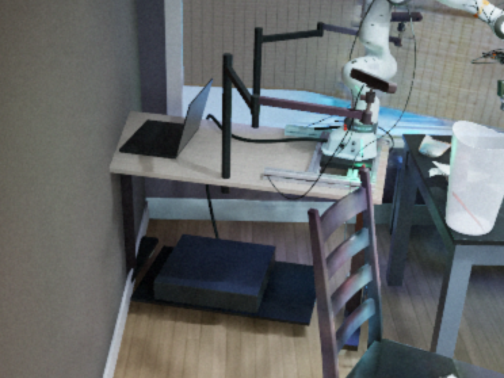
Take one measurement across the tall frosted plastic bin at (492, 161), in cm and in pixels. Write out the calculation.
Actual size ≈ 36.3 cm
Edge pixels: (453, 230), (490, 128)
Size in pixels = √((490 − 453)² + (230 − 128)²) = 109 px
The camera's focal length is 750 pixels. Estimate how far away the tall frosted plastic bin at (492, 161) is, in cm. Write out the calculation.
Depth = focal length × actual size ÷ size in pixels = 750 × 36.3 ÷ 109 = 249.8 cm
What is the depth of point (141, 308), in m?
3.328
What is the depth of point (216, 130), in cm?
322.1
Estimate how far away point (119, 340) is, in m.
3.061
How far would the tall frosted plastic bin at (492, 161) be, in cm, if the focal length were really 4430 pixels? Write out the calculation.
Depth = focal length × actual size ÷ size in pixels = 4430 × 36.3 ÷ 109 = 1475.3 cm
